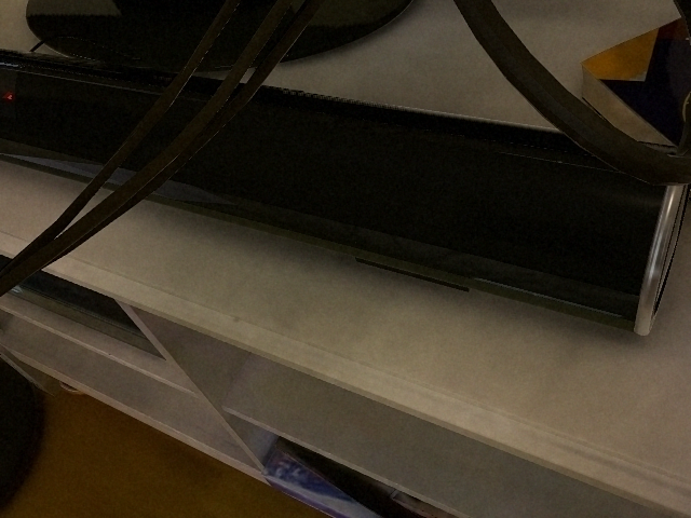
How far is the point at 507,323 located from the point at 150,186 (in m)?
0.174

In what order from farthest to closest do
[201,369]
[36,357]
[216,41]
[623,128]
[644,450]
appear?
[36,357], [201,369], [216,41], [623,128], [644,450]

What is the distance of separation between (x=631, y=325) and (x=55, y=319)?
71.4 centimetres

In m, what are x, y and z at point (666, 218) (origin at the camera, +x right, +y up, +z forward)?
(0.118, 0.015, 0.246)

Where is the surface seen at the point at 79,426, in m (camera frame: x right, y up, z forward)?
(-0.456, -0.288, 1.150)

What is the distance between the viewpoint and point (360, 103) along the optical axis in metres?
0.322

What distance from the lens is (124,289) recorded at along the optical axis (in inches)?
15.85

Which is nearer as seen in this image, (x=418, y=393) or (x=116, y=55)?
(x=418, y=393)

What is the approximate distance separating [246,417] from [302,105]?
0.421 metres

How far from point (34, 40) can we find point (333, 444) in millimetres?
470

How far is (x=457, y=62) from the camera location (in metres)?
0.454

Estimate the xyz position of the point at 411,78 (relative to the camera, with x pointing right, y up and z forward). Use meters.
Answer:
(0.045, 0.122, 0.455)

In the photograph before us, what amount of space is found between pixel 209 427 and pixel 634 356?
2.269ft

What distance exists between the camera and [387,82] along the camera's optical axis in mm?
458

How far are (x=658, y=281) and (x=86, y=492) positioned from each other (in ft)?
3.396

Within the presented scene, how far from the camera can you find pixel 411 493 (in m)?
0.588

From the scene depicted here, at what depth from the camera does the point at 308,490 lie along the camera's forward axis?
752 mm

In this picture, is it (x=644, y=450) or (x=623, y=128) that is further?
(x=623, y=128)

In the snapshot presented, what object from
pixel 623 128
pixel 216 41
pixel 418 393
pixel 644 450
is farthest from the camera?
pixel 216 41

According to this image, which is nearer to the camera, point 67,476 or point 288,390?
point 288,390

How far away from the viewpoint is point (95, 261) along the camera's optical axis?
1.366 ft

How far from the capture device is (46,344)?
1049 millimetres

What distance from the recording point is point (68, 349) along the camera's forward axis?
103.3cm
